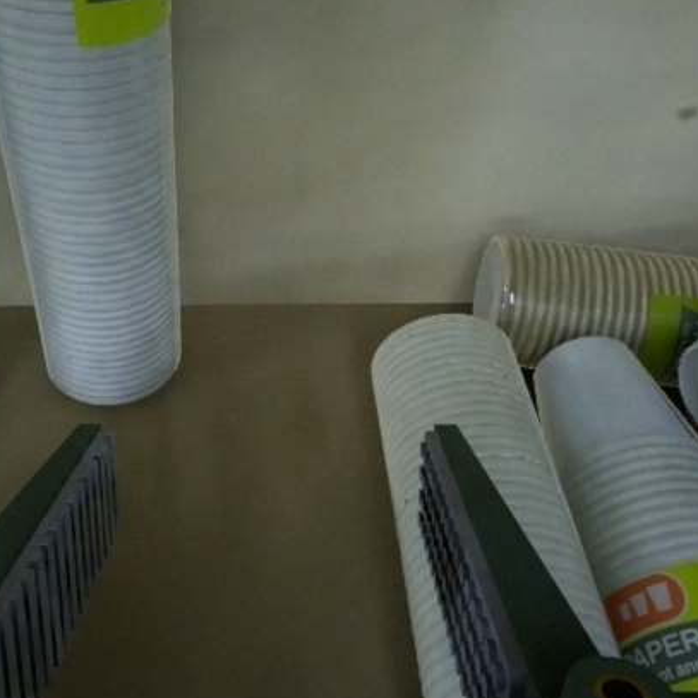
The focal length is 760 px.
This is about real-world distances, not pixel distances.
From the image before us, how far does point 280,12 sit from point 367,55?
3.4 cm

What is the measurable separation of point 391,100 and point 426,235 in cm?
6.6

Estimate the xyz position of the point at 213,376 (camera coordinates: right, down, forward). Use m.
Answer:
(-0.054, 0.011, 0.299)

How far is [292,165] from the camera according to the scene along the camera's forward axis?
283 millimetres

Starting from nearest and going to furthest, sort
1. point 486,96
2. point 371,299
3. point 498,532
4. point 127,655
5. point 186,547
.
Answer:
point 498,532 < point 127,655 < point 186,547 < point 486,96 < point 371,299

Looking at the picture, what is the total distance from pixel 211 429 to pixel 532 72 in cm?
17.5

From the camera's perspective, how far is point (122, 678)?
21.8 centimetres

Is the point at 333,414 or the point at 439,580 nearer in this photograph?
the point at 439,580

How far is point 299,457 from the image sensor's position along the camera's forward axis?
0.277m

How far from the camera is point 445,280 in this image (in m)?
0.337

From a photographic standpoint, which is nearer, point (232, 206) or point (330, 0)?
point (330, 0)

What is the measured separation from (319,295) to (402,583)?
0.435 feet

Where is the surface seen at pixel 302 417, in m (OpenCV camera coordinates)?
(-0.018, 0.026, 0.290)

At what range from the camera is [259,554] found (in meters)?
0.249

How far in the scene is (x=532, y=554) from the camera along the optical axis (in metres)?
0.114

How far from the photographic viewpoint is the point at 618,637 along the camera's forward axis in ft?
0.691

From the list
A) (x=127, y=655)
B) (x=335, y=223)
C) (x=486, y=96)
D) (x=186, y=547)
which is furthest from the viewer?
(x=335, y=223)

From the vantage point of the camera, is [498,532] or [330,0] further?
[330,0]

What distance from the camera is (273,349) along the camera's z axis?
31.3cm

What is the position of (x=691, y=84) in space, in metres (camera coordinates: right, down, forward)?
(0.128, -0.099, 0.283)

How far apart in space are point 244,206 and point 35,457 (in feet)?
0.395

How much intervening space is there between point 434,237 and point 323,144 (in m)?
0.067

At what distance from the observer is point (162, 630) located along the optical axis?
0.228 metres
